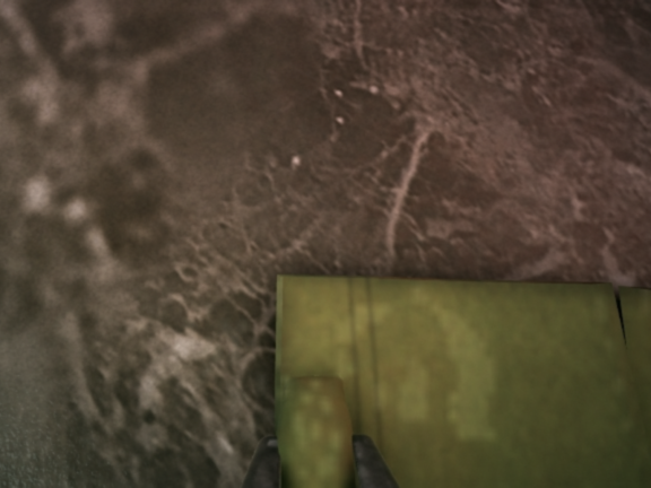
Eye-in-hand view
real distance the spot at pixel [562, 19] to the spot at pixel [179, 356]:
132 mm
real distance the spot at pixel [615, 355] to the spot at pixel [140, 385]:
100 mm
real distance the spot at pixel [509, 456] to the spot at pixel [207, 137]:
98 mm
